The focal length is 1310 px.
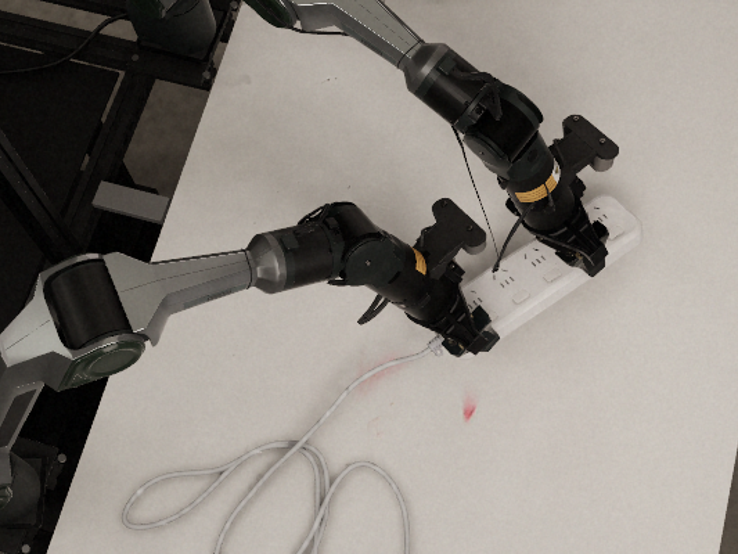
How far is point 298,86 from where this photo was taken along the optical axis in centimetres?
161.6

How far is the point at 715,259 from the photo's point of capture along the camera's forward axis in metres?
1.495

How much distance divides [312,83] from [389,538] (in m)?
0.569

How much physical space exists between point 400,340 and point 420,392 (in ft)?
0.216

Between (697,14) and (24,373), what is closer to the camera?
(24,373)

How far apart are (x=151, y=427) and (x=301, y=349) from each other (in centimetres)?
18.9

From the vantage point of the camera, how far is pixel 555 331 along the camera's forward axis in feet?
4.842

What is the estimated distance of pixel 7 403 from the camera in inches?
46.09

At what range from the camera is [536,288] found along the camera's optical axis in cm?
139.8

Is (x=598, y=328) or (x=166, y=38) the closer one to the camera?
(x=598, y=328)

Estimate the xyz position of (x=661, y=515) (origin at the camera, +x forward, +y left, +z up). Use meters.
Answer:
(1.392, -0.310, -0.254)

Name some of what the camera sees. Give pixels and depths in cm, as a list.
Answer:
- gray power cord (320, 511): 140.4 cm

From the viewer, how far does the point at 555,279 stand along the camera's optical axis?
1.400 meters

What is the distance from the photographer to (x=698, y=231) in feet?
4.951

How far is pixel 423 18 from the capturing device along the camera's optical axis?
1.641 metres

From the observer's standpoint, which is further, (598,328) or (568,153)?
(598,328)

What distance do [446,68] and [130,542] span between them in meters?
0.617

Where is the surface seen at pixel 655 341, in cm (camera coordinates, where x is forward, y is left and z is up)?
(146.4, -32.0, -7.2)
